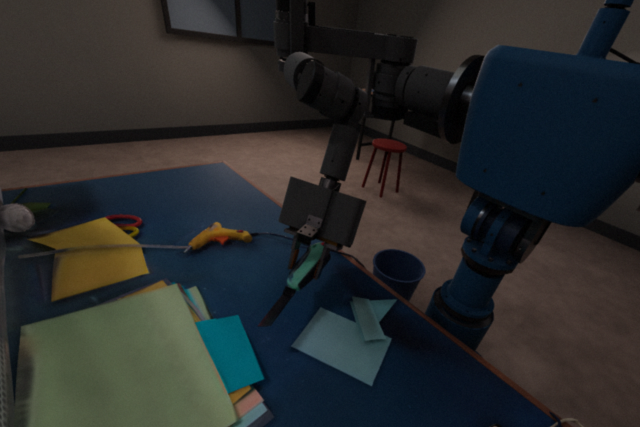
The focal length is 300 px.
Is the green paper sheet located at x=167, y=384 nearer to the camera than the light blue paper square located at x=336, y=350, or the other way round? The green paper sheet.
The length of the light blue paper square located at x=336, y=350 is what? About 15 centimetres.
